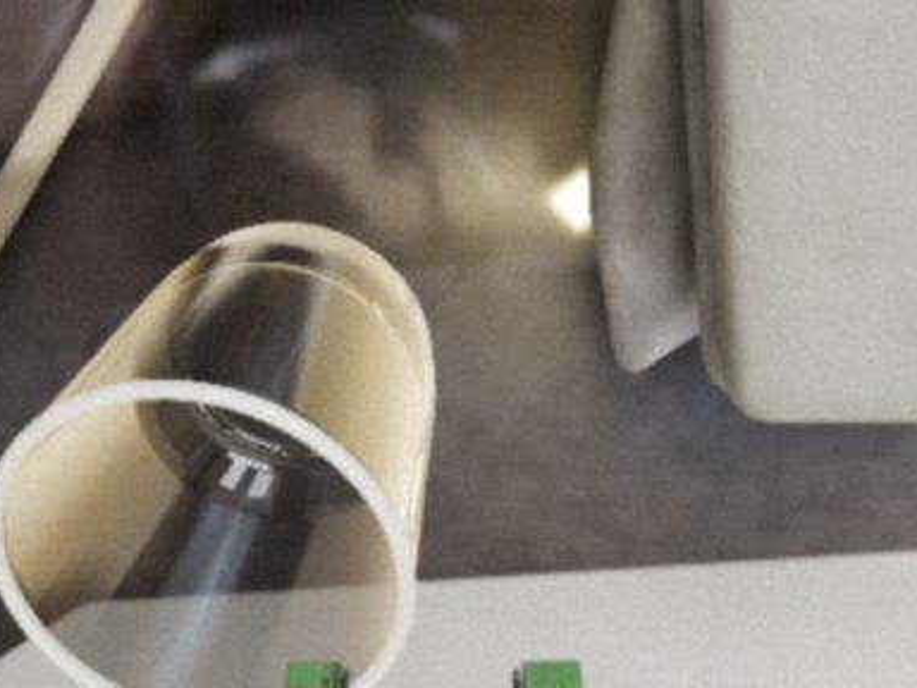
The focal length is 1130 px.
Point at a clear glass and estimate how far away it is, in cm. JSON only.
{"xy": [182, 447], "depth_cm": 25.8}
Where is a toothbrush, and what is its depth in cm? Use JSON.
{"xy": [65, 84], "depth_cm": 23.8}
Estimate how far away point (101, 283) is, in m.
0.265
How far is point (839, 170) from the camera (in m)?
0.170
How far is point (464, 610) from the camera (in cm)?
27.3
